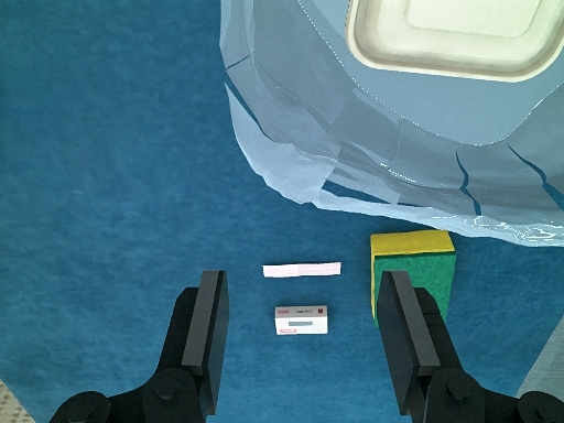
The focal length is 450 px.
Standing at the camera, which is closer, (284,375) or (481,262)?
(481,262)

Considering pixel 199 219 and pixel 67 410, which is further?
pixel 199 219

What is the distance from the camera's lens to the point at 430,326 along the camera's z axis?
0.126 m

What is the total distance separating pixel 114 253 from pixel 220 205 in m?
0.128

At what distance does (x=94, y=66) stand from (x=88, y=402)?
10.89 inches

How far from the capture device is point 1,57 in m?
0.315

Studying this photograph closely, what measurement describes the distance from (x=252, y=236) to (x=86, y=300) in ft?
0.691

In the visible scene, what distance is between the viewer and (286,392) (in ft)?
2.006

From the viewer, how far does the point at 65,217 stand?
16.21 inches

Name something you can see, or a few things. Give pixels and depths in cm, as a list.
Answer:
- small white box (310, 321): 48.0 cm
- pale pink strip (323, 271): 44.7 cm

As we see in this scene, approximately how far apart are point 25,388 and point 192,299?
0.623 meters

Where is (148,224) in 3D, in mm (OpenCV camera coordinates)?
(-123, 12, 415)

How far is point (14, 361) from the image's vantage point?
1.887 feet

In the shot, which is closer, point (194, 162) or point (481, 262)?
point (194, 162)

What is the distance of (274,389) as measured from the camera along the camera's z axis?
0.606 meters

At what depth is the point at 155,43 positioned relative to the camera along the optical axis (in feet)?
1.005

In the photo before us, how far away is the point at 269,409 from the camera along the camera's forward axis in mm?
643

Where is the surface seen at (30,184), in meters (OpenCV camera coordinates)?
(-0.217, -0.023, 0.388)
